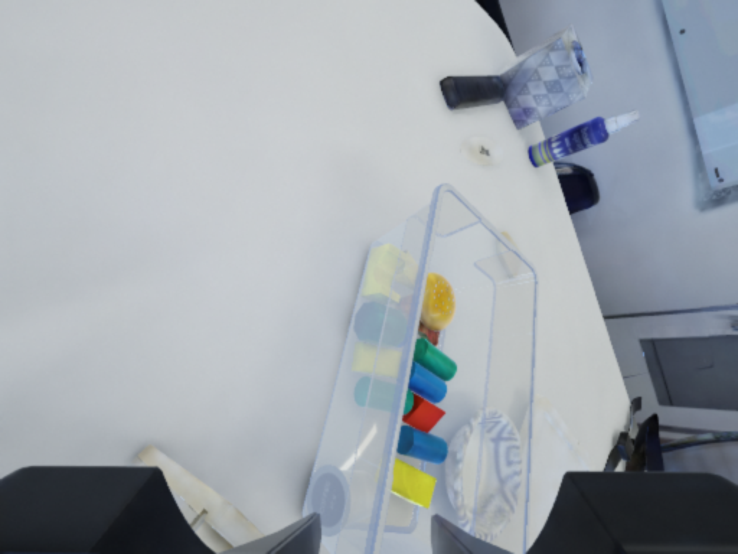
depth from camera for the red block at [427, 414]
In cm, please. Number only.
Answer: 38.8
the depth at the yellow block at [408, 482]? In cm, please. Number only.
Answer: 37.4
Give the depth of the blue spray bottle at [594, 129] relative to the camera. In cm, please. Number only.
Answer: 68.7
